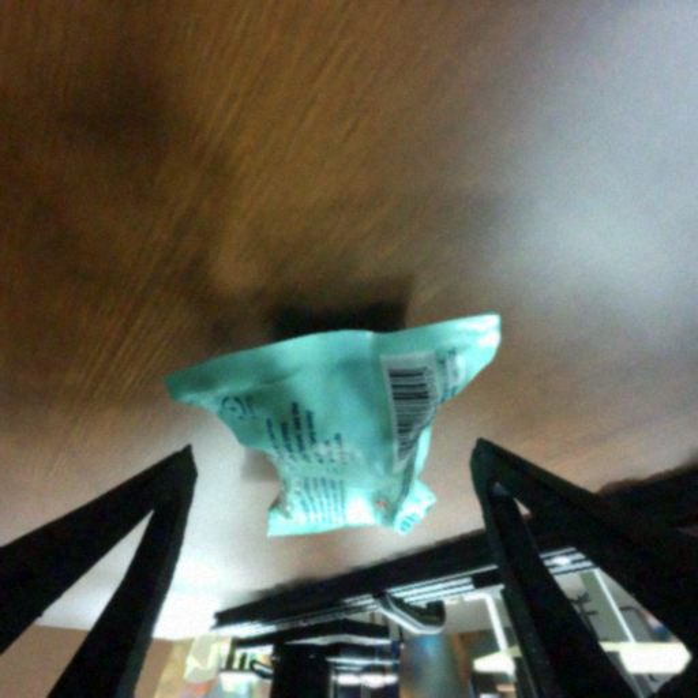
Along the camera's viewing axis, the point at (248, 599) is 35.1 centimetres out.
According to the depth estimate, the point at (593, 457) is 14.0 centimetres from the camera.
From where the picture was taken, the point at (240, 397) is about 7.1 centimetres away.
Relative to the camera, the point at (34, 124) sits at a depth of 6.1 centimetres.
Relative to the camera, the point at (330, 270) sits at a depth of 8.1 centimetres.
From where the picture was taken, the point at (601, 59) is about 5.4 centimetres away.
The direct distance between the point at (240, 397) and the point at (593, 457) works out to 17.5 centimetres.
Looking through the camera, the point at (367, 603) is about 26.6 centimetres away.
